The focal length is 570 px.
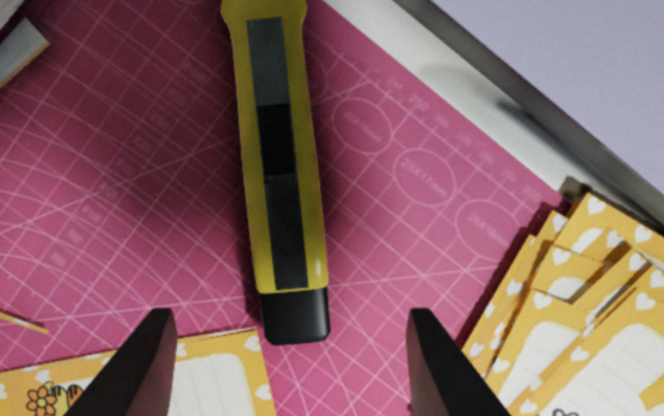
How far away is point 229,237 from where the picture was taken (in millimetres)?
199

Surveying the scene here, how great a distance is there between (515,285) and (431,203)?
4.0 cm

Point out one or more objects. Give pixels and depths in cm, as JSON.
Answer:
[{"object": "lavender box", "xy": [475, 59], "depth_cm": 18.5}, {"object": "yellow craft knife", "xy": [282, 194], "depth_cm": 18.3}]

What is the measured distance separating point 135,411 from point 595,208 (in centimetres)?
16.0

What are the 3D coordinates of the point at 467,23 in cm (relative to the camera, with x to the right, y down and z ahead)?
(3.8, -5.2, 16.5)

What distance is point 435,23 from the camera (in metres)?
0.18

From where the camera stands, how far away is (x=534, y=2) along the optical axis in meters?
0.16

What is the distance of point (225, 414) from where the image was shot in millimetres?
207

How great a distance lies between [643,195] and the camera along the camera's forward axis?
192 mm

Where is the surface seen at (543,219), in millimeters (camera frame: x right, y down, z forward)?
(73, 4, 202)

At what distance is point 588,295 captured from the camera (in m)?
0.20

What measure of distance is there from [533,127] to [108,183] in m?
0.15

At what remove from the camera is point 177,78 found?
7.49 inches

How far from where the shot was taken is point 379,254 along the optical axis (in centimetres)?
20.2

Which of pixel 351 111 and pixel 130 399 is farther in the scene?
pixel 351 111

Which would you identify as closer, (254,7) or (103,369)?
(103,369)

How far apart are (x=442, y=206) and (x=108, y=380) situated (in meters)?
0.13
